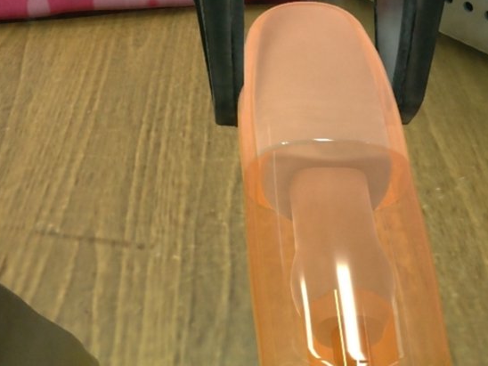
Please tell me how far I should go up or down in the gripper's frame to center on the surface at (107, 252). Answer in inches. Down: 2.7in.
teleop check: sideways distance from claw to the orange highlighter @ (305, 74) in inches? Right: 0.2in.
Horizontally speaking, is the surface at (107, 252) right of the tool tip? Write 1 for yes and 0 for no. 0
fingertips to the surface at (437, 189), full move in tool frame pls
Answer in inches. Right: 3.2in / down: 2.2in / forward: 7.9in.
